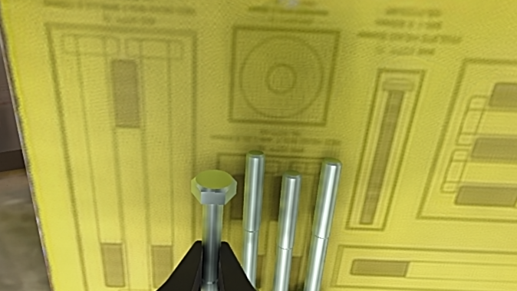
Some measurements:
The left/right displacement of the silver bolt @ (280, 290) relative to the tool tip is 30 millimetres to the right.
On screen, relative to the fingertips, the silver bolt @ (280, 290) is lower.
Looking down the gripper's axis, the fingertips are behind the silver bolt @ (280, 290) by 7 millimetres.
